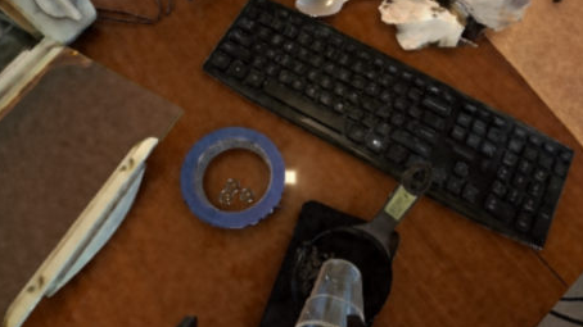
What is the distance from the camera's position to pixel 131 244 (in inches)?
10.31

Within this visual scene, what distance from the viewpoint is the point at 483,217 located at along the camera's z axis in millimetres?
280

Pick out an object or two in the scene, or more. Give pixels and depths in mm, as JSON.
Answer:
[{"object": "blue tape roll", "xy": [236, 218], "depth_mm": 249}, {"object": "black keyboard", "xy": [295, 54], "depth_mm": 316}, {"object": "white crumpled paper", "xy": [429, 28], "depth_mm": 333}]

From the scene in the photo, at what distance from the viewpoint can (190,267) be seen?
0.851 feet

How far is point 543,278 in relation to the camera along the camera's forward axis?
27.7cm

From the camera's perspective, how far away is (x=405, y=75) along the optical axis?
30.9 cm

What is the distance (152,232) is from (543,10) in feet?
2.037

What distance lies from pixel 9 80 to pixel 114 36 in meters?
0.120

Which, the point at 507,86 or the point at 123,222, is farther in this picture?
the point at 507,86

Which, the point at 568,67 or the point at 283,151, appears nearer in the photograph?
the point at 283,151

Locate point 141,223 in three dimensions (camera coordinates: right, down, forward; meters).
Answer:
(-0.159, 0.064, 0.268)

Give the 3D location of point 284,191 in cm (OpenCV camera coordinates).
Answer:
(-0.9, 3.2, 28.6)

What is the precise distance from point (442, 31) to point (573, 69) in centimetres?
20.4

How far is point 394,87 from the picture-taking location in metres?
0.306

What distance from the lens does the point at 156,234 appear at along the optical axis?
0.266 metres

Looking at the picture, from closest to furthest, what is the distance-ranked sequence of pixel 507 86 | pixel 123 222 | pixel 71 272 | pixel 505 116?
pixel 71 272 → pixel 123 222 → pixel 505 116 → pixel 507 86

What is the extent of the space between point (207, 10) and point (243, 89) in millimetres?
139

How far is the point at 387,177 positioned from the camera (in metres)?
0.298
